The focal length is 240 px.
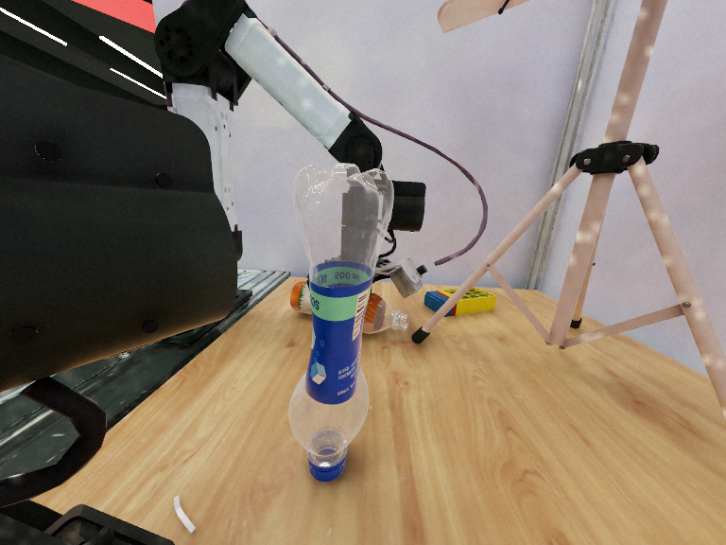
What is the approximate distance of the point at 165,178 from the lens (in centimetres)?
6.0

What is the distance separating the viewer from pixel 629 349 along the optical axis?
15.62 inches

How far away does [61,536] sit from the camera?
0.086 meters

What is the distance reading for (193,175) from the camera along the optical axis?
0.075 metres

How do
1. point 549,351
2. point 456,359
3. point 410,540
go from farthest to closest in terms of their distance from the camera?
point 549,351, point 456,359, point 410,540

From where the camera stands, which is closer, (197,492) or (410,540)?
(410,540)

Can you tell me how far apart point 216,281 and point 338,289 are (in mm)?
63

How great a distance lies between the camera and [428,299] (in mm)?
516

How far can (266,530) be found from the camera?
0.158 meters

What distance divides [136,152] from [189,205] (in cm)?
1.6

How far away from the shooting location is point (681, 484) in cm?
19.7

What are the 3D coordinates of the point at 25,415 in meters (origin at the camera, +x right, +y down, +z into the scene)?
(-0.319, 0.136, 0.228)

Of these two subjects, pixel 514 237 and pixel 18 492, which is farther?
pixel 514 237

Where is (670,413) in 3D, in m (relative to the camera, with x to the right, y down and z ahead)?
(0.344, 0.157, 0.270)

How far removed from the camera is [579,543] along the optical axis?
0.159 meters

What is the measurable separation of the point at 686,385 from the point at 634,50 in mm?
407

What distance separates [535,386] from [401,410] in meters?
0.180
